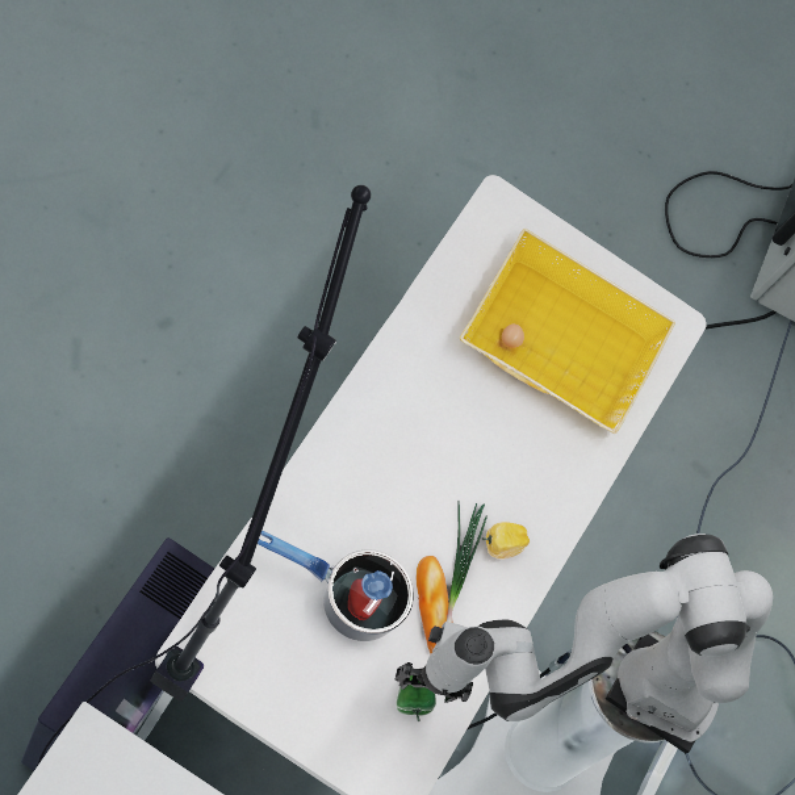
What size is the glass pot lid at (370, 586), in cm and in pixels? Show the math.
Physical size ~ 17.4 cm
Opposite edges: (370, 549), (370, 633)
Size in the image = 633 - 549 = 84 px
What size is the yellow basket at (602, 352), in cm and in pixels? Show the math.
Physical size ~ 39.6 cm
Opposite edges: (490, 285), (647, 376)
Size in the image = sqrt((647 - 490)**2 + (376 - 285)**2) = 181 px
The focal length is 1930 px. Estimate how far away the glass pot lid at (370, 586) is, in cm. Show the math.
Depth = focal length * physical size / size in the image = 1930 * 17.4 / 84 = 399.8 cm
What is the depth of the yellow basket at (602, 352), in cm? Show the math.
Depth = focal length * physical size / size in the image = 1930 * 39.6 / 181 = 422.3 cm
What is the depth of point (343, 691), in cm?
383.9
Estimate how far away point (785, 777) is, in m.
4.85
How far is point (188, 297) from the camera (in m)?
4.89
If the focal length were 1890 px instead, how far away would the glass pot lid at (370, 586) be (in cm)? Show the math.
Depth = focal length * physical size / size in the image = 1890 * 17.4 / 84 = 391.5 cm
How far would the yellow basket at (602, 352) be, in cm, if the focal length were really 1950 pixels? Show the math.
Depth = focal length * physical size / size in the image = 1950 * 39.6 / 181 = 426.6 cm
